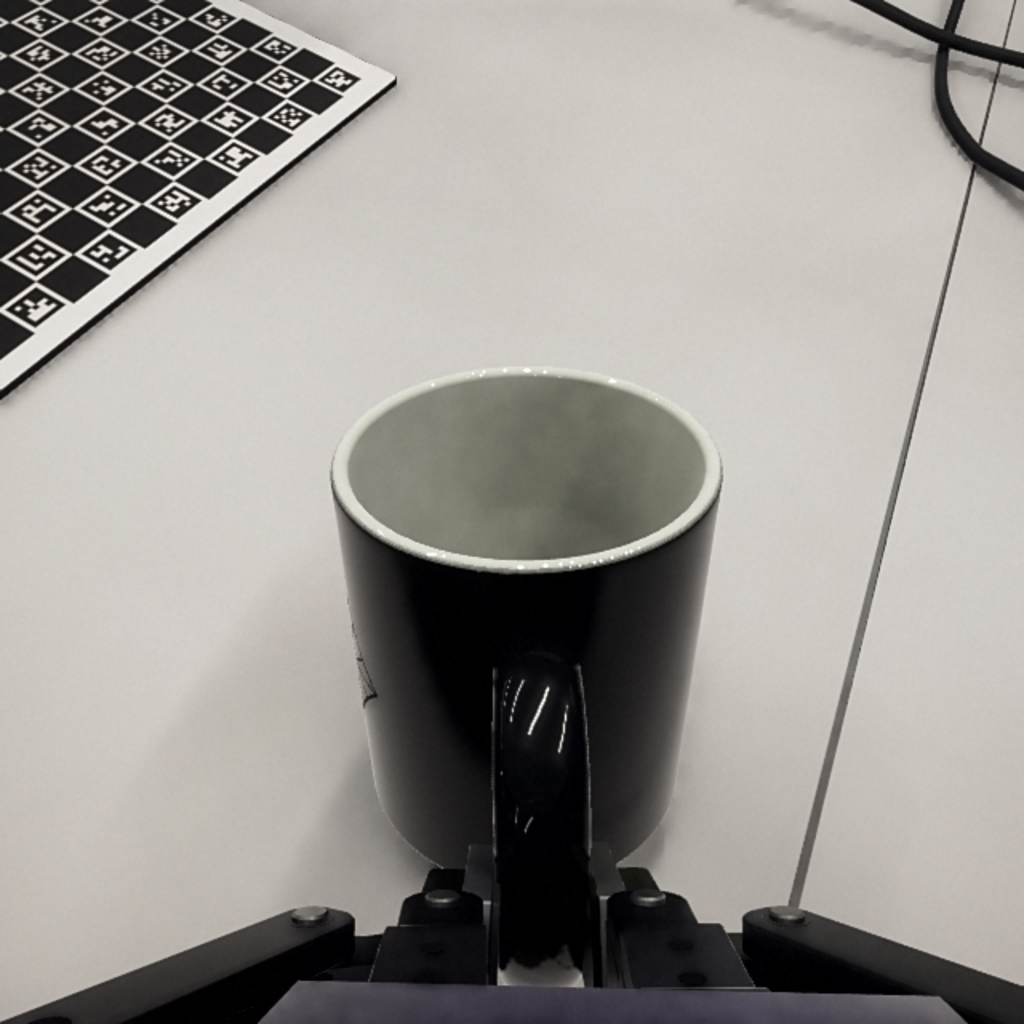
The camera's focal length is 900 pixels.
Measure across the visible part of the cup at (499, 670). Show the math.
Actual size ≈ 7.5 cm
Edges: (355, 648), (689, 700)
Apparent size = √((689 - 355)² + (700 - 648)²) = 338 px
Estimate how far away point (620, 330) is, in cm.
36.1
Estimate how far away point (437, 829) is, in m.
0.21
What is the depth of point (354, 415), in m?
0.33
